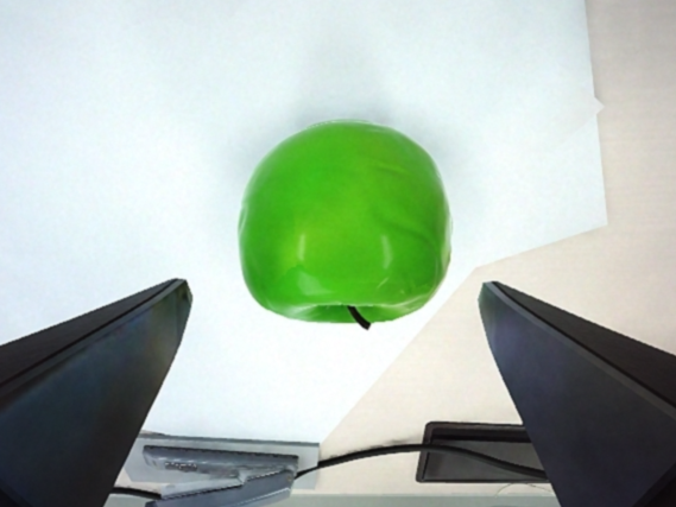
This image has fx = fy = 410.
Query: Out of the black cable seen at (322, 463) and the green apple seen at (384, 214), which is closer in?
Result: The nearer one is the green apple.
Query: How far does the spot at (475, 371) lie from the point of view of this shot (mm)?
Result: Around 292 millimeters.
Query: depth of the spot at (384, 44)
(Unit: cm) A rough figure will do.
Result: The spot at (384, 44) sits about 16 centimeters away.
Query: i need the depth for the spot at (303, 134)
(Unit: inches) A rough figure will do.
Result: The depth is 5 inches.
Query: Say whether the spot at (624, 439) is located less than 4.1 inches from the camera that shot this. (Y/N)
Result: Y
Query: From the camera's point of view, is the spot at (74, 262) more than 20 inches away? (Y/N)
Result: N
